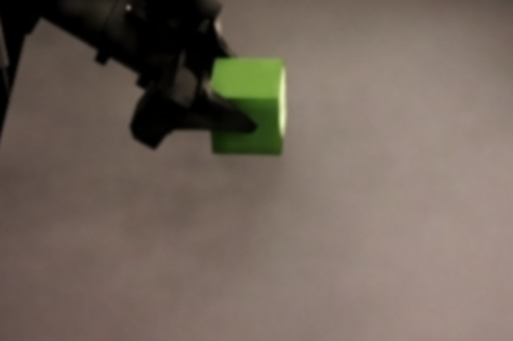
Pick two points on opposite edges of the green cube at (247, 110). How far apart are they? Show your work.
Physical size ~ 8.4 cm
Opposite edges: (246, 154), (249, 58)
Apparent size = sqrt((249 - 246)**2 + (154 - 58)**2) = 96 px
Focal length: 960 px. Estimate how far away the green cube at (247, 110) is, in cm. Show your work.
Distance = focal length * physical size / apparent size = 960 * 8.4 / 96 = 84.0 cm
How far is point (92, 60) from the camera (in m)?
1.07
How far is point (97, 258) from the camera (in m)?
0.80
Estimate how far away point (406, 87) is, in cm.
98.1
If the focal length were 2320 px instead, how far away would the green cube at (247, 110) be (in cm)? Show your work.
Distance = focal length * physical size / apparent size = 2320 * 8.4 / 96 = 203.0 cm
